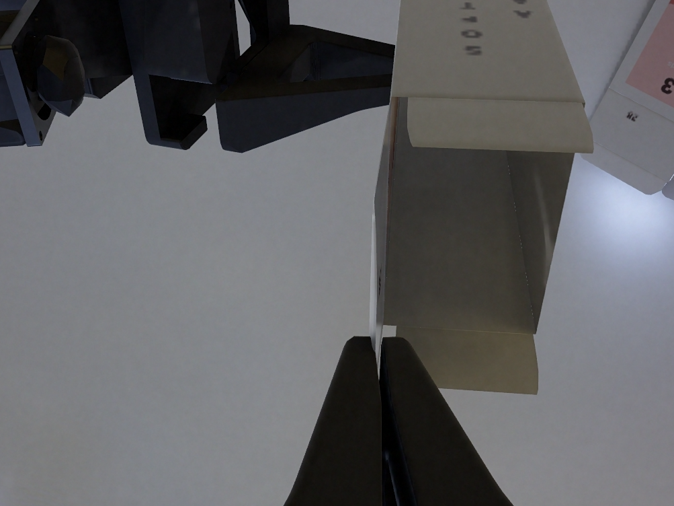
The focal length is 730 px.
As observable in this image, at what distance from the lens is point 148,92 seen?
233 millimetres

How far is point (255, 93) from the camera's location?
0.742 feet

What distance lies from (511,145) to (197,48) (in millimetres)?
144

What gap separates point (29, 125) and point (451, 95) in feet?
0.351

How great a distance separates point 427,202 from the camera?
172 mm

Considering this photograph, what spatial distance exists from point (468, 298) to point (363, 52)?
0.131 meters

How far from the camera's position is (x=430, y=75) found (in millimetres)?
114

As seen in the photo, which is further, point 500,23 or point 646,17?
point 646,17

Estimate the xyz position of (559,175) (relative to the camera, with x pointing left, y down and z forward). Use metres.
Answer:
(-0.038, -0.013, 0.124)

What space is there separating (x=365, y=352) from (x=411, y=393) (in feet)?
0.037

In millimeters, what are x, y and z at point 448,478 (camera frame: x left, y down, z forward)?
(-10, 20, 63)

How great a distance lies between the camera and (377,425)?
7.1 centimetres

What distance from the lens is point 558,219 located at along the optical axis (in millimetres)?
122

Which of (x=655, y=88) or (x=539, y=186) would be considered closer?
(x=539, y=186)

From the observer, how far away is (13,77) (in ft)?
0.529

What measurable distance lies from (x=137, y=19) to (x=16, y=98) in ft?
0.212

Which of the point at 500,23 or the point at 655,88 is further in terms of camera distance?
the point at 655,88

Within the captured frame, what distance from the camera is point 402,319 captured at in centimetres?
14.0

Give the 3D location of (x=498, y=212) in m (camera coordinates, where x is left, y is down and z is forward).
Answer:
(-0.037, -0.009, 0.168)

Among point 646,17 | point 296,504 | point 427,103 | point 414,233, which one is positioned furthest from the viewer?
point 646,17

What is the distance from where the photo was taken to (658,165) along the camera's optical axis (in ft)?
1.152

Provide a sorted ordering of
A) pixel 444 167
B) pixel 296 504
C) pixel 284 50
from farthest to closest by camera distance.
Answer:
pixel 284 50 → pixel 444 167 → pixel 296 504
